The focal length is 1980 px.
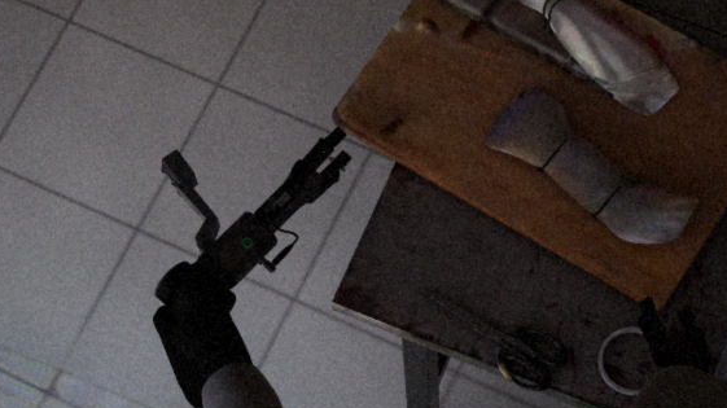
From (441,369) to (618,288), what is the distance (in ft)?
2.218

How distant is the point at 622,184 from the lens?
2.442m

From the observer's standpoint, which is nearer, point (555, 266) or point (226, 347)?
point (226, 347)

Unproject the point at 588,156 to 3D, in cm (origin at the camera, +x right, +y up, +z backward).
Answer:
(28.0, 5.9, -245.5)

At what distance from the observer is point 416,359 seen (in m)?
2.832

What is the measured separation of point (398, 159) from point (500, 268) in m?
0.192

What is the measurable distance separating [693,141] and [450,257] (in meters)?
0.342

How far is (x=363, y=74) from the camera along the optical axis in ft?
8.383

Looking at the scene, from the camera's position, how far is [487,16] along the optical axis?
2576 millimetres

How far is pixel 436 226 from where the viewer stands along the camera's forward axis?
8.163ft

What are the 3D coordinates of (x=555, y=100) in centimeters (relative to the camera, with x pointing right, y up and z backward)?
(24.3, 13.1, -251.0)

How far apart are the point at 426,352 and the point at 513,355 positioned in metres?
0.385

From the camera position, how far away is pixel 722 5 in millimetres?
2586

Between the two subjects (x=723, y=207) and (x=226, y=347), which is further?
(x=723, y=207)

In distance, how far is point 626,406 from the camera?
239.3 cm

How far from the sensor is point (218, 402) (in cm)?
224.1
